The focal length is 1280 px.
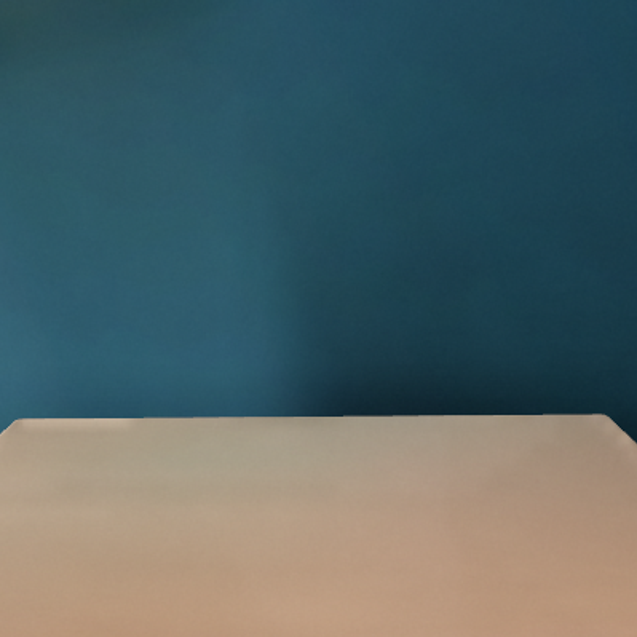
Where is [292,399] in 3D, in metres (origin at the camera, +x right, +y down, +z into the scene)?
(-0.003, 0.010, 0.161)

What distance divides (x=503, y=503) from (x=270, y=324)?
0.228ft

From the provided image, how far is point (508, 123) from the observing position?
15.6 cm

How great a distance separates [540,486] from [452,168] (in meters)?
0.066

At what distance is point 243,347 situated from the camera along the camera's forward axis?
0.524 ft

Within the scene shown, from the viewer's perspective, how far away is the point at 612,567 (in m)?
0.079

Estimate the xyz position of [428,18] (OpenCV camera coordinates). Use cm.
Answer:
(1.3, -3.5, 15.5)

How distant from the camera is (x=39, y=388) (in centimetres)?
16.0

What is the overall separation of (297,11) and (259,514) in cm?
8.1

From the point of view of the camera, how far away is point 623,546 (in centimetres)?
8.3

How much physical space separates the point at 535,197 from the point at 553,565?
8.4cm

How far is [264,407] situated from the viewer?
161 mm

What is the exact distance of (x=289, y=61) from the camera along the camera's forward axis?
15.5cm

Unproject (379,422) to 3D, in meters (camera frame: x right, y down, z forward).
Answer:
(0.006, 0.010, 0.122)

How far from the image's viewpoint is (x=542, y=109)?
15.6 cm

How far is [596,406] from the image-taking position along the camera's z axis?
0.528ft
